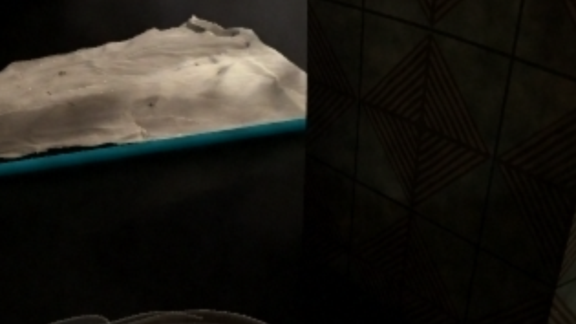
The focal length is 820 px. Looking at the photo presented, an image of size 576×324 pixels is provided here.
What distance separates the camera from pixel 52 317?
28.0cm

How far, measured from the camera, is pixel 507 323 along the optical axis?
0.25 metres

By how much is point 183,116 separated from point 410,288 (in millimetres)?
189

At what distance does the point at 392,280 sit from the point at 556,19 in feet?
0.36

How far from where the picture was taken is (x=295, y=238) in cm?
33.0

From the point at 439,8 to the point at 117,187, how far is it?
0.18 m

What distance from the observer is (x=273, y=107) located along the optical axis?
0.44 meters

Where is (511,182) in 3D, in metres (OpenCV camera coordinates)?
(0.062, 0.006, 0.233)

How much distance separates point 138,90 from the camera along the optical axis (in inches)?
17.75

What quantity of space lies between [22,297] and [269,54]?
0.26m

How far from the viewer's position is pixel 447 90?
0.24 meters

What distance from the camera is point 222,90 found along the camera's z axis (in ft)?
1.50

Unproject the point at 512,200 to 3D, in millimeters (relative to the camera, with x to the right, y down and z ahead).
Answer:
(63, 11, 234)

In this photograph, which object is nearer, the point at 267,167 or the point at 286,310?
the point at 286,310

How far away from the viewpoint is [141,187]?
364mm

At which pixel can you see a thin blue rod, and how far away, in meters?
(191,143), 0.393 meters
